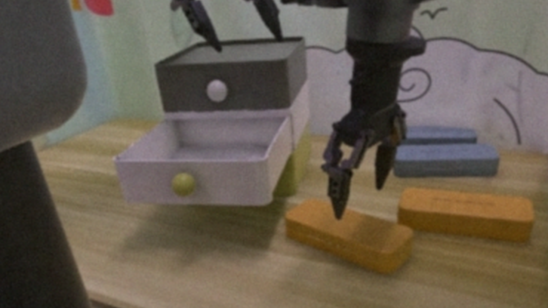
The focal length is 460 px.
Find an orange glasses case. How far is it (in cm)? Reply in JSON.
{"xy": [384, 249], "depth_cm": 52.9}
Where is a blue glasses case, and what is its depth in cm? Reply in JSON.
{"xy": [468, 159], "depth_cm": 73.3}
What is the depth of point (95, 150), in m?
1.008
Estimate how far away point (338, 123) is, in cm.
48.4
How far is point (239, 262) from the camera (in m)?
0.588
